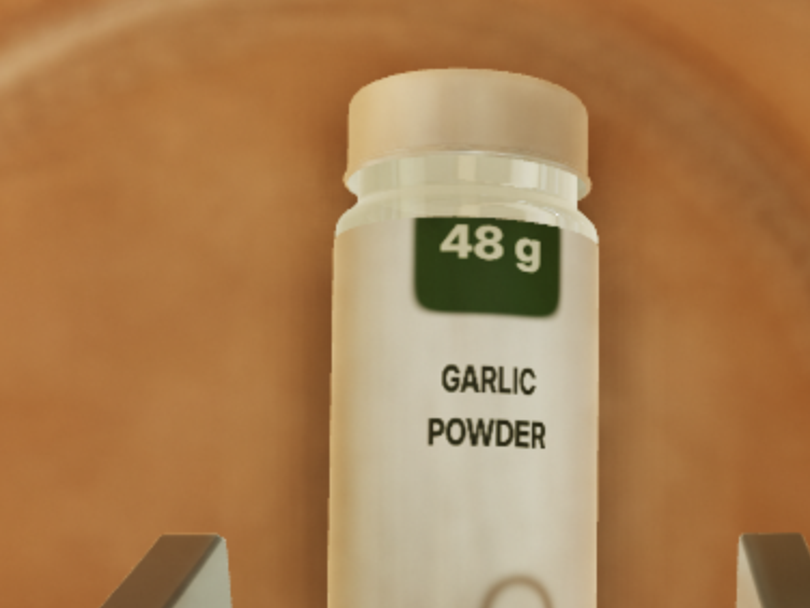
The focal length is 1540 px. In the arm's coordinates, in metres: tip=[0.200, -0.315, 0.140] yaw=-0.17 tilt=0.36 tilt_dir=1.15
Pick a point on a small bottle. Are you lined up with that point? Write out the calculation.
Small bottle: at (490, 348)
Spot straight below the gripper: (474, 601)
Error right in the picture ≈ 0.003 m
Error up in the picture ≈ 0.038 m
Picture right, in the arm's axes = (cos(yaw), sin(yaw)) = (cos(-0.17), sin(-0.17)) = (0.986, -0.169)
Picture up, in the arm's axes = (-sin(yaw), cos(yaw)) = (0.169, 0.986)
Move = error right × picture right + error up × picture up = 0.003 × (0.986, -0.169) + 0.038 × (0.169, 0.986) = (0.009, 0.037) m
Goal = tip + move = (0.200, -0.315) + (0.009, 0.037) = (0.209, -0.278) m
Length of the move = √(0.009² + 0.037²) = 0.038 m
Lined up (within 0.02 m)? 0.038 ≥ 0.02, so no
